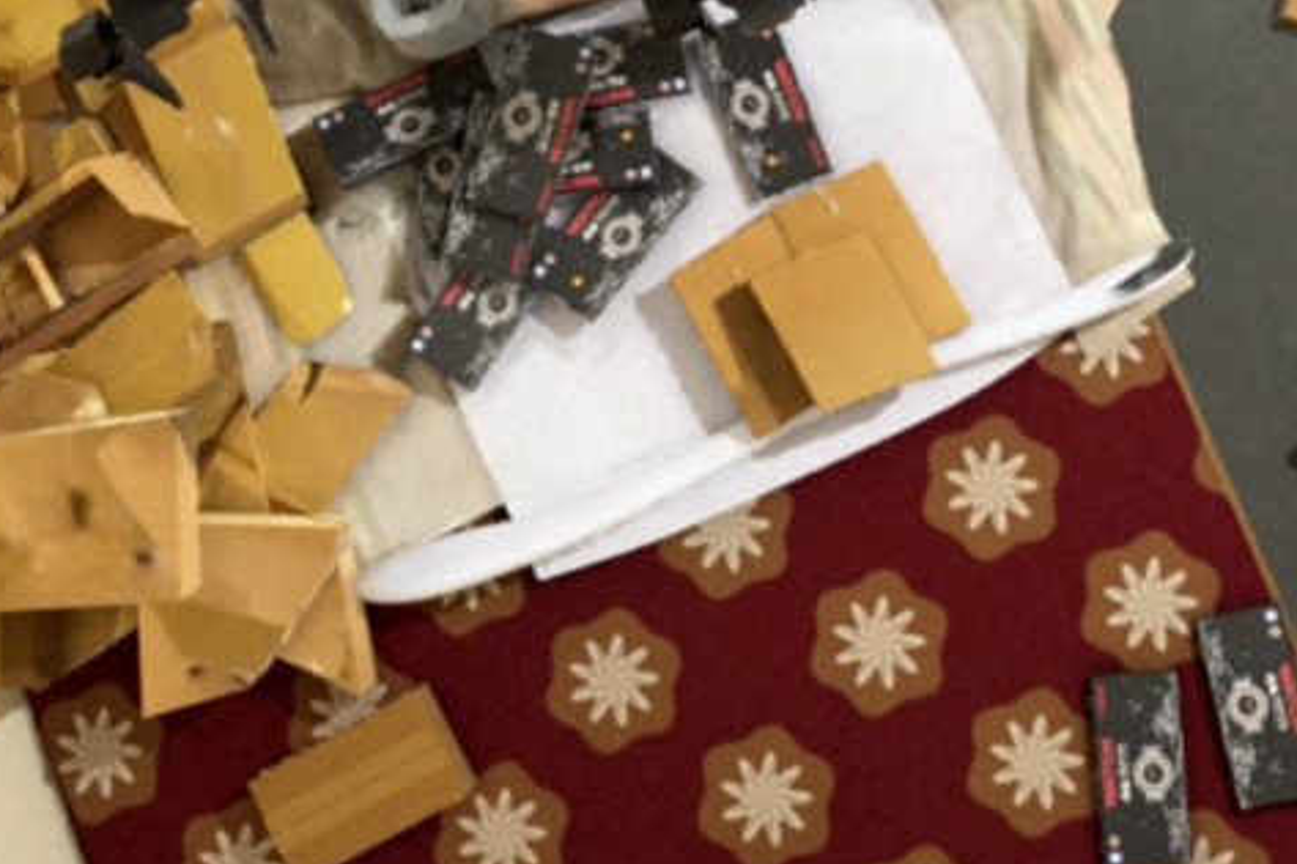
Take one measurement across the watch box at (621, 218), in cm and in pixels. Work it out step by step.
True size: about 18.1 cm
Edge pixels: (558, 298), (671, 157)
Apparent size = sqrt((671 - 558)^2 + (298 - 157)^2) = 181 px
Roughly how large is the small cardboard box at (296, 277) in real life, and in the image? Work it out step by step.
True size: about 11.4 cm
Edge pixels: (267, 233), (329, 326)
Apparent size = sqrt((329 - 267)^2 + (326 - 233)^2) = 112 px
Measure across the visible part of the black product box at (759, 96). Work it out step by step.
True size: about 18.1 cm
Edge pixels: (729, 19), (795, 186)
Apparent size = sqrt((795 - 729)^2 + (186 - 19)^2) = 180 px
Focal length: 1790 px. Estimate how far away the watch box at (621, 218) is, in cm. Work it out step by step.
Distance = focal length * true size / apparent size = 1790 * 18.1 / 181 = 179.0 cm
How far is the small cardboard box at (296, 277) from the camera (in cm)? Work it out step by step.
Distance = focal length * true size / apparent size = 1790 * 11.4 / 112 = 182.2 cm
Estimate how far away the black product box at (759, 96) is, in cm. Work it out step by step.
Distance = focal length * true size / apparent size = 1790 * 18.1 / 180 = 180.0 cm
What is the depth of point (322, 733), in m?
1.818
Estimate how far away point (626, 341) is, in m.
1.814
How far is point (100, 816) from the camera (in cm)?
183.1
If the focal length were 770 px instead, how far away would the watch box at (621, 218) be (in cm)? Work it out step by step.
Distance = focal length * true size / apparent size = 770 * 18.1 / 181 = 77.0 cm
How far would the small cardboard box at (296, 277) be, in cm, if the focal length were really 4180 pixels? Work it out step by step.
Distance = focal length * true size / apparent size = 4180 * 11.4 / 112 = 425.5 cm
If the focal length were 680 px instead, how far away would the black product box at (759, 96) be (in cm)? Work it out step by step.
Distance = focal length * true size / apparent size = 680 * 18.1 / 180 = 68.4 cm
